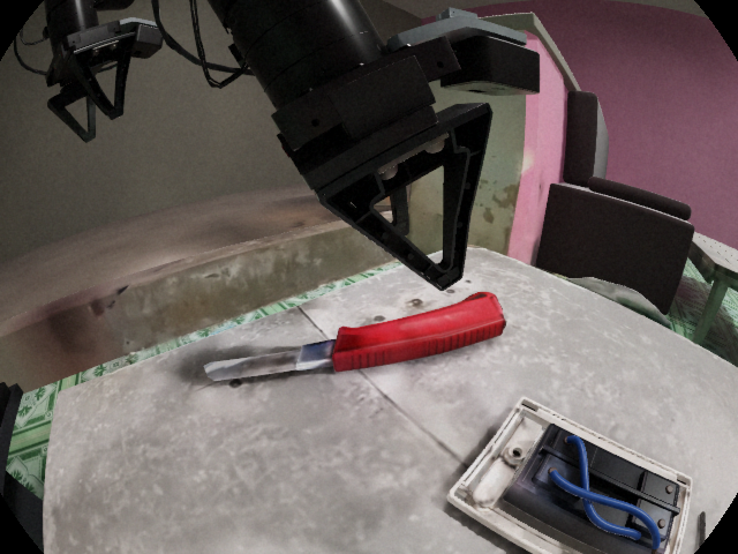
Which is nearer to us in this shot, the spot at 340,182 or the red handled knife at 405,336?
the spot at 340,182
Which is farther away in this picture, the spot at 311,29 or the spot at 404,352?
the spot at 404,352
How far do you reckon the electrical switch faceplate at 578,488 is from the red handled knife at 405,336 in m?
about 0.124 m
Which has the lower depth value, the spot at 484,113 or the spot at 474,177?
the spot at 484,113
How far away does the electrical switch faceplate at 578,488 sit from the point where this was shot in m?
about 0.064 m
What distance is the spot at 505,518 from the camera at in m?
about 0.079 m
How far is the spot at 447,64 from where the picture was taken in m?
about 0.076 m
